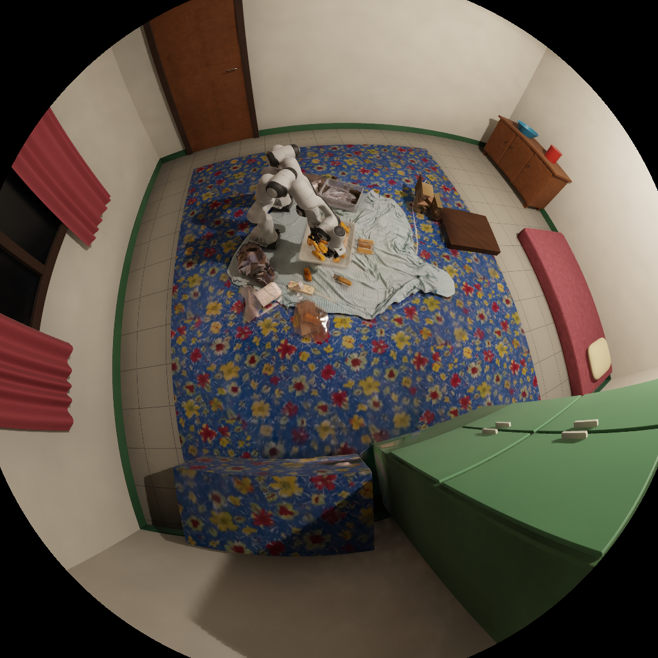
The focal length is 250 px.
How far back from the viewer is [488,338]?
1663 mm

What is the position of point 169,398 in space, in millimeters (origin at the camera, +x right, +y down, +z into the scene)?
(-1110, 480, 1415)

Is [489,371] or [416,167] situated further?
[416,167]

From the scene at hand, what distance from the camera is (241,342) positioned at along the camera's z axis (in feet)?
5.123

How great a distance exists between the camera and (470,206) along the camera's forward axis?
6.905ft

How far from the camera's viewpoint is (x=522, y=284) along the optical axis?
1857 mm

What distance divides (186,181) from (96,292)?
1.563 meters

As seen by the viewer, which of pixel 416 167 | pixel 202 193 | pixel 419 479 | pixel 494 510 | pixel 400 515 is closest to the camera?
pixel 494 510

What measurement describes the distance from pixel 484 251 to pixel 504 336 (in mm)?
801

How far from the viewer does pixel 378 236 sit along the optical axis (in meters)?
1.862

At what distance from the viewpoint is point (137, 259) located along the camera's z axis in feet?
5.654

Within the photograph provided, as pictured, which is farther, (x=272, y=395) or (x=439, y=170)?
(x=439, y=170)

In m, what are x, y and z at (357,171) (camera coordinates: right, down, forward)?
(0.288, -1.583, 2.120)

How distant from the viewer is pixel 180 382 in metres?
1.453

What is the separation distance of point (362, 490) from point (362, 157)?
290.3cm

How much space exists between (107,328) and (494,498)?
2.330m

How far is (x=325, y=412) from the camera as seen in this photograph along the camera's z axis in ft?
4.788
